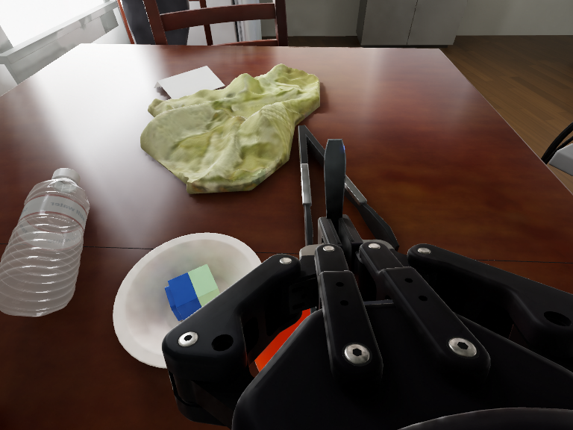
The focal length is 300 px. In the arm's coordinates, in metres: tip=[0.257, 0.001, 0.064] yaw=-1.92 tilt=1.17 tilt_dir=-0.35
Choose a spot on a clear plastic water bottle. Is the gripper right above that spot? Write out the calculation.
Clear plastic water bottle: pixel (32, 272)
Where the gripper would land: (321, 307)
Error right in the image ≈ -0.247 m
Error up in the image ≈ 0.048 m
Image right, in the arm's axes = (cos(yaw), sin(yaw)) = (cos(-1.92), sin(-1.92)) = (-0.342, -0.940)
Image up, in the arm's axes = (-sin(yaw), cos(yaw)) = (0.940, -0.342)
Move = error right × image right + error up × image up = -0.247 × (-0.342, -0.940) + 0.048 × (0.940, -0.342) = (0.130, 0.216) m
Goal = tip + move = (0.257, 0.001) + (0.130, 0.216) = (0.387, 0.217) m
Length of the move = √(0.130² + 0.216²) = 0.252 m
Lined up (within 0.02 m)? 0.252 ≥ 0.02, so no
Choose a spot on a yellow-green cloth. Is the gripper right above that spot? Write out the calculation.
Yellow-green cloth: pixel (188, 140)
Where the gripper would land: (321, 307)
Error right in the image ≈ -0.169 m
Error up in the image ≈ 0.321 m
Image right, in the arm's axes = (cos(yaw), sin(yaw)) = (cos(-1.92), sin(-1.92)) = (-0.342, -0.940)
Image up, in the arm's axes = (-sin(yaw), cos(yaw)) = (0.940, -0.342)
Move = error right × image right + error up × image up = -0.169 × (-0.342, -0.940) + 0.321 × (0.940, -0.342) = (0.360, 0.049) m
Goal = tip + move = (0.257, 0.001) + (0.360, 0.049) = (0.617, 0.050) m
Length of the move = √(0.360² + 0.049²) = 0.363 m
Lined up (within 0.02 m)? 0.363 ≥ 0.02, so no
